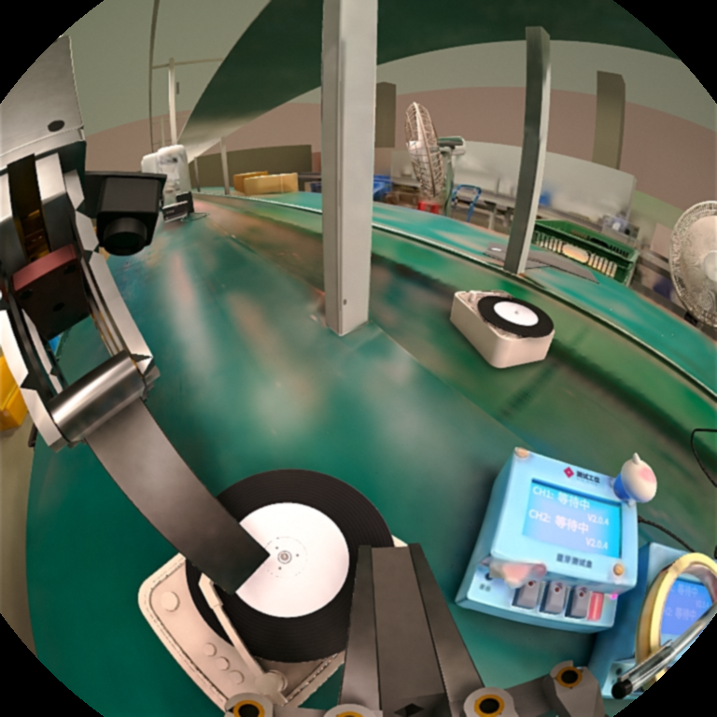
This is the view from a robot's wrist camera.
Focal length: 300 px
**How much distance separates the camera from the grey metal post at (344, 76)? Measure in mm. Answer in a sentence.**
Relative to the camera, the grey metal post at (344, 76) sits at a depth of 187mm.

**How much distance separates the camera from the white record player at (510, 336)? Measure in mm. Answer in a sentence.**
Relative to the camera, the white record player at (510, 336) sits at a depth of 311mm.

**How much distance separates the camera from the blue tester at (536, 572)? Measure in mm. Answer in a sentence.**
Relative to the camera, the blue tester at (536, 572) sits at a depth of 104mm.

